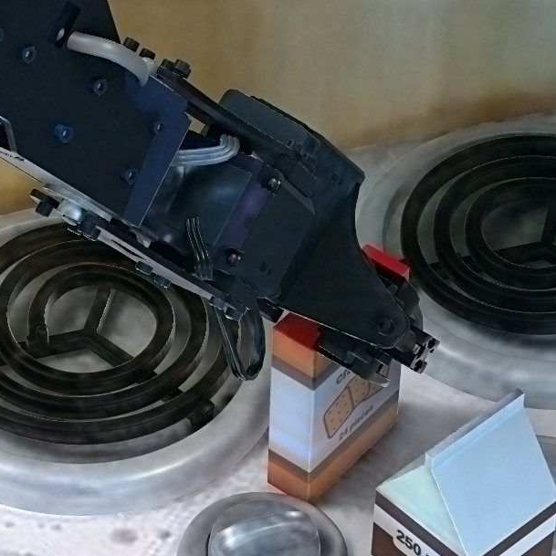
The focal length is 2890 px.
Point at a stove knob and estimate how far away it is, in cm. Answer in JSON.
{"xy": [277, 540], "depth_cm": 90.4}
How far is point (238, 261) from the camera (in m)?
0.75
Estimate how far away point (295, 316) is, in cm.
89.0
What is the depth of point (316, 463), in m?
0.92
